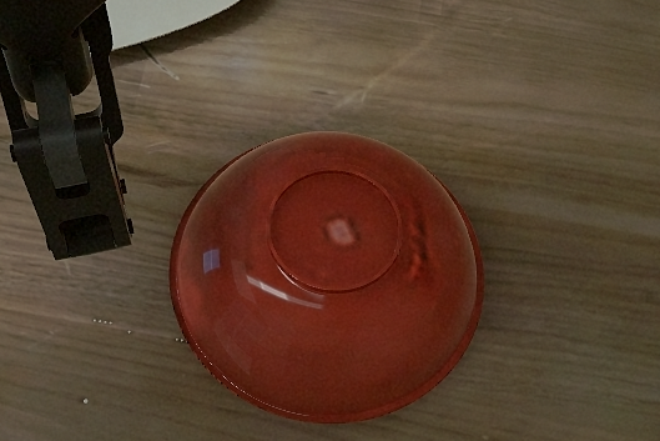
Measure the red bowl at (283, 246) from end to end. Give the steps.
Physical size ≈ 16.5 cm
Edge pixels: (168, 277), (484, 277)
Size in pixels = 484 - 168 = 316 px
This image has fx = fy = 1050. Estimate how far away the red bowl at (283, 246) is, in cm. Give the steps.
Depth = focal length · physical size / size in pixels = 1050 · 16.5 / 316 = 54.8 cm
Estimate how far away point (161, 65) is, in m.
0.612
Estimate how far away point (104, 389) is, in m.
0.527
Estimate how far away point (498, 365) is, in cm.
54.3
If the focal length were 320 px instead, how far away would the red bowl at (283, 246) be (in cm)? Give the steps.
Depth = focal length · physical size / size in pixels = 320 · 16.5 / 316 = 16.7 cm
